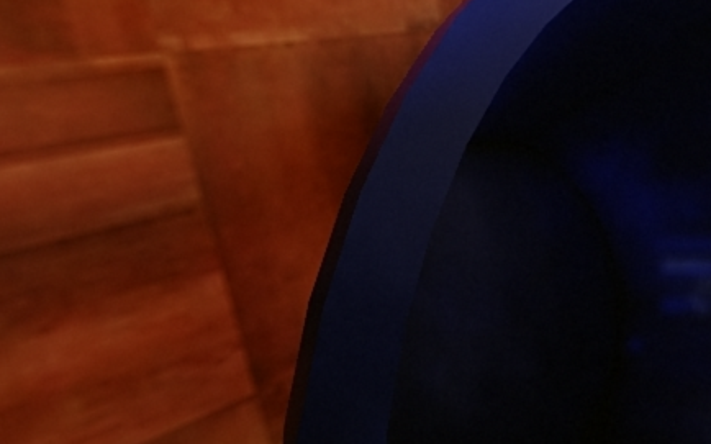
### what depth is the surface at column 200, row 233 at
Around 15.6 cm.

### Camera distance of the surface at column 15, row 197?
Its depth is about 13.4 cm.

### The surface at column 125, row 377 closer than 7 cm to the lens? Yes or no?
no

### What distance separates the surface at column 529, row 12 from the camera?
About 7.9 cm.

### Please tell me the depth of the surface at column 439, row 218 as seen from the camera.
About 19.2 cm from the camera.

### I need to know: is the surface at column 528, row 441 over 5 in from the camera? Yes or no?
yes

